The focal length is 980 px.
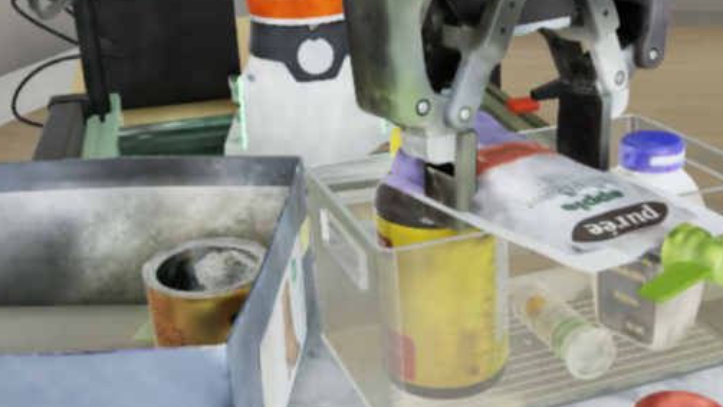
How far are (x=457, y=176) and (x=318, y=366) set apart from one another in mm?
336

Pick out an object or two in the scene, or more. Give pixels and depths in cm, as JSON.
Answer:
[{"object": "food pouch", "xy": [574, 202], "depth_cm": 33.7}]

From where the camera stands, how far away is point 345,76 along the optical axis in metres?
0.980

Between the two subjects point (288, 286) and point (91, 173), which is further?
point (91, 173)

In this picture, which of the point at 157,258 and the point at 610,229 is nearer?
the point at 610,229

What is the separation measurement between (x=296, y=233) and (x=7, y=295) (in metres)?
0.254

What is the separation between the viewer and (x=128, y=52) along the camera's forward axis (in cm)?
133.4

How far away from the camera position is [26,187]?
2.347 ft

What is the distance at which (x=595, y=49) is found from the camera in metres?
0.361

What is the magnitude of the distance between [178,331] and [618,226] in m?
0.371

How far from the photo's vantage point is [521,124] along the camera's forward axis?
1087 millimetres

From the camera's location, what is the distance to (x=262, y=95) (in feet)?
3.235

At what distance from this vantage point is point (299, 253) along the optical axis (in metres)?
0.649

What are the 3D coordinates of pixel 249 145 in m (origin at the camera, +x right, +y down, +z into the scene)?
(-0.115, -0.059, 1.011)

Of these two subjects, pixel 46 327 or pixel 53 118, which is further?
pixel 53 118

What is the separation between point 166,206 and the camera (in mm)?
715

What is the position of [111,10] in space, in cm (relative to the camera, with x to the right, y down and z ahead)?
(-33.3, -25.6, 131.0)

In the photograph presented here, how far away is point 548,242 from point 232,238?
15.86 inches
